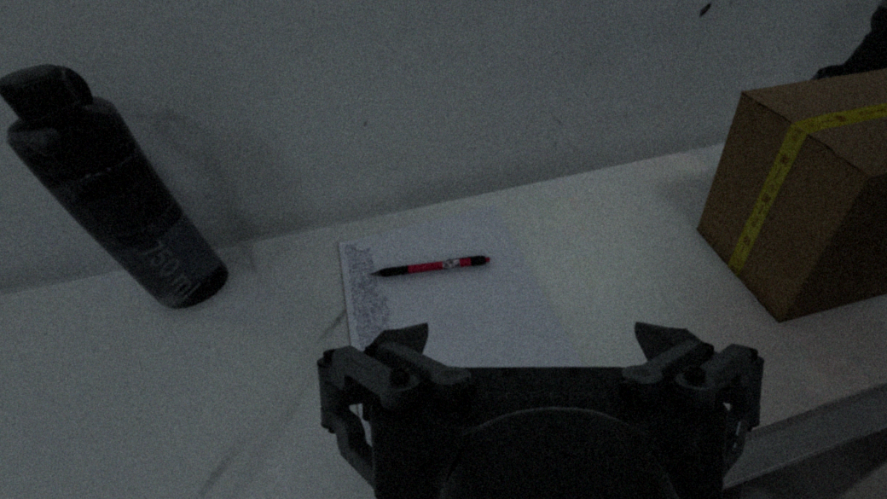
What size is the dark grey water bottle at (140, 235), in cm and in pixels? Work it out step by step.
Real size: about 16.2 cm
Endpoints: (97, 174), (191, 306)
Size in the image = sqrt((191 - 97)^2 + (306 - 174)^2) = 162 px
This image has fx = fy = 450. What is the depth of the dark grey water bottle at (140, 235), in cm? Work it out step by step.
Depth = focal length * real size / size in the image = 450 * 16.2 / 162 = 45.0 cm
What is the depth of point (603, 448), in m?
0.079
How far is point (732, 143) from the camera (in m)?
0.474
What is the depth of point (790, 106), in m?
0.415
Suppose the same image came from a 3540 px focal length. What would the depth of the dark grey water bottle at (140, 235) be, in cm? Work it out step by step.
Depth = focal length * real size / size in the image = 3540 * 16.2 / 162 = 354.0 cm
